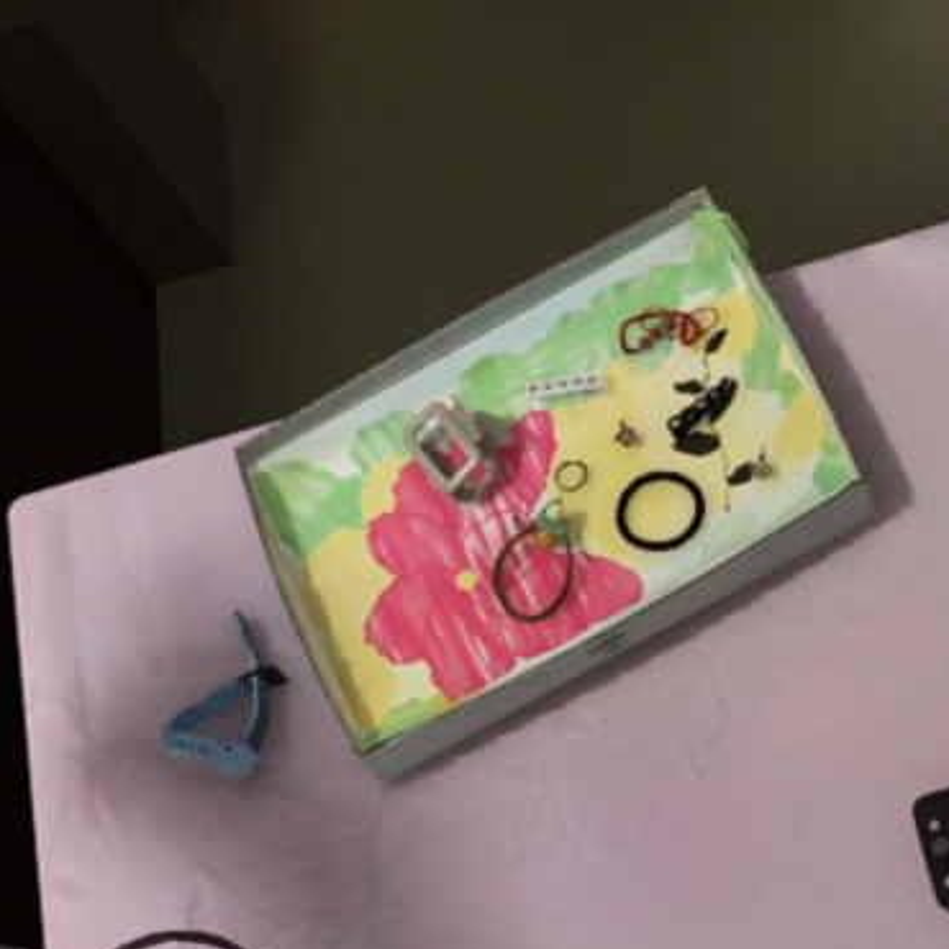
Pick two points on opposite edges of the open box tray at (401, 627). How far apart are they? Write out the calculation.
True size ≈ 37.4 cm
Edges: (291, 620), (800, 343)
Size in the image = √((800 - 291)² + (620 - 343)²) = 579 px
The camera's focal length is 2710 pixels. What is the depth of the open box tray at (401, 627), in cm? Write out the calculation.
Depth = focal length · true size / size in the image = 2710 · 37.4 / 579 = 175.1 cm
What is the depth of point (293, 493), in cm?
180.3
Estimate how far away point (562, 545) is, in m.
1.729
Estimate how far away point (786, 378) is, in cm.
172.2
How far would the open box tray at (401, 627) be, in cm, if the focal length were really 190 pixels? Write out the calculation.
Depth = focal length · true size / size in the image = 190 · 37.4 / 579 = 12.3 cm
